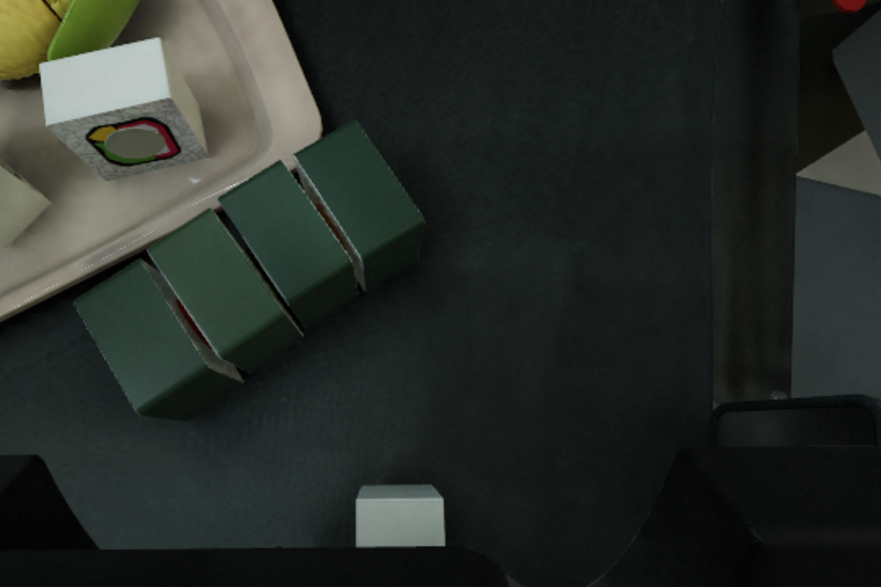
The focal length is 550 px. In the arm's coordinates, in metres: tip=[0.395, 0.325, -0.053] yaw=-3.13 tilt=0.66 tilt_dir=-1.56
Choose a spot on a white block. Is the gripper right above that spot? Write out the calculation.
White block: at (132, 97)
Spot straight below the gripper: (378, 554)
Error right in the image: about -0.070 m
Error up in the image: about 0.128 m
Image right, in the arm's axes = (cos(yaw), sin(yaw)) = (cos(-3.13), sin(-3.13)) = (-1.000, -0.012)
Image up, in the arm's axes = (-sin(yaw), cos(yaw)) = (0.012, -1.000)
Move = error right * image right + error up * image up = -0.070 * (-1.000, -0.012) + 0.128 * (0.012, -1.000) = (0.072, -0.127) m
New position = tip + move = (0.395, 0.325) + (0.072, -0.127) = (0.467, 0.198) m
Length of the move = sqrt(0.072^2 + (-0.127)^2) = 0.146 m
Lined up (within 0.02 m)? 0.146 >= 0.02, so no
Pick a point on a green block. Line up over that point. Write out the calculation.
Green block: at (328, 284)
Spot straight below the gripper: (378, 554)
Error right in the image: about -0.012 m
Error up in the image: about 0.073 m
Image right, in the arm's axes = (cos(yaw), sin(yaw)) = (cos(-3.13), sin(-3.13)) = (-1.000, -0.012)
Image up, in the arm's axes = (-sin(yaw), cos(yaw)) = (0.012, -1.000)
Move = error right * image right + error up * image up = -0.012 * (-1.000, -0.012) + 0.073 * (0.012, -1.000) = (0.013, -0.073) m
New position = tip + move = (0.395, 0.325) + (0.013, -0.073) = (0.408, 0.252) m
Length of the move = sqrt(0.013^2 + (-0.073)^2) = 0.074 m
Lined up before the move (within 0.02 m)? 0.074 >= 0.02, so no
